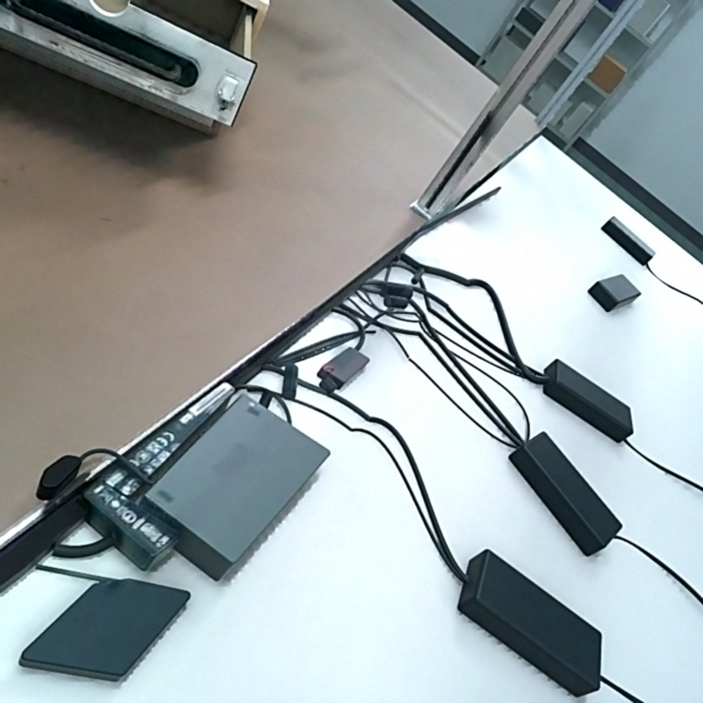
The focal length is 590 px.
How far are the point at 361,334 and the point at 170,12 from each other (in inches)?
20.73

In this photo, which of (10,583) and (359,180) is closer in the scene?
(10,583)

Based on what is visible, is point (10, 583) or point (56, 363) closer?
point (10, 583)

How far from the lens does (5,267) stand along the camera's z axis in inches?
22.45

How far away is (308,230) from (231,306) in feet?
0.772

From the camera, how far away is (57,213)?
648mm

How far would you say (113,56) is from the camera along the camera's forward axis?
24.28 inches

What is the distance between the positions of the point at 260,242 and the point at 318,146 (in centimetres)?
35.1

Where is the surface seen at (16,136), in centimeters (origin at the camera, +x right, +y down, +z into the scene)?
(-39.2, -25.2, 69.4)

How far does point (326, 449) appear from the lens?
60.8cm

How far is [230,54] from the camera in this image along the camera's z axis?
2.167 feet

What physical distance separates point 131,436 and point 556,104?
6.101ft

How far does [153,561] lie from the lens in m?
0.475

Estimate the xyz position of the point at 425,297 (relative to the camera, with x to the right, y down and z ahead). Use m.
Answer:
(0.120, -0.089, 0.967)

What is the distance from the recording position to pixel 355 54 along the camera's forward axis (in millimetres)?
1498

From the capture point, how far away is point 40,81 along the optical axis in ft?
2.574

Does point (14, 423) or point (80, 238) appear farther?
point (80, 238)
